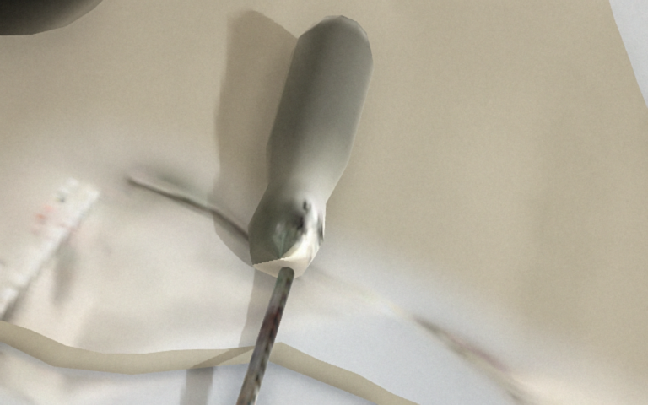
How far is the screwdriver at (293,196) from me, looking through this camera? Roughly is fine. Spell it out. fifty centimetres
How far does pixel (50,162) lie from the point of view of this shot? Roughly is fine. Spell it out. forty-nine centimetres
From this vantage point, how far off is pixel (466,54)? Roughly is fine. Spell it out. fifty-nine centimetres
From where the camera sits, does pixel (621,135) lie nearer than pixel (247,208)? no
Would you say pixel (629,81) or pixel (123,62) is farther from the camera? pixel (629,81)
